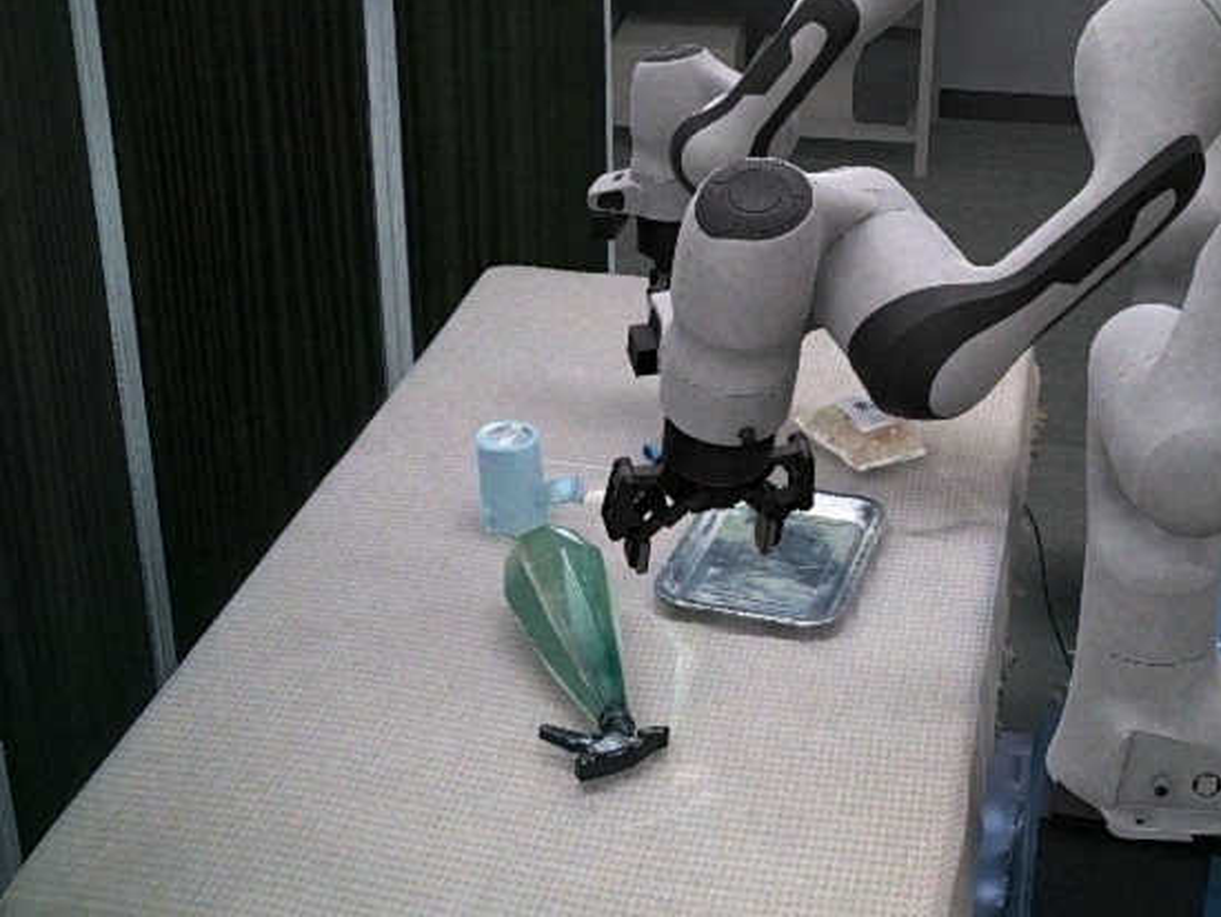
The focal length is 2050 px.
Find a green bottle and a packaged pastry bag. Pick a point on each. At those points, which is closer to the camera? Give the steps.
Green bottle: pixel (582, 589), depth: about 185.4 cm
Packaged pastry bag: pixel (849, 422), depth: about 222.7 cm
Depths: 185.4 < 222.7
Answer: green bottle
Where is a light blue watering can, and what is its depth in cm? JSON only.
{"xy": [507, 498], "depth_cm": 206.7}
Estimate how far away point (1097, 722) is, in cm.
165.3
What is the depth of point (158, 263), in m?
2.517
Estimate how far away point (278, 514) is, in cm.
284.7
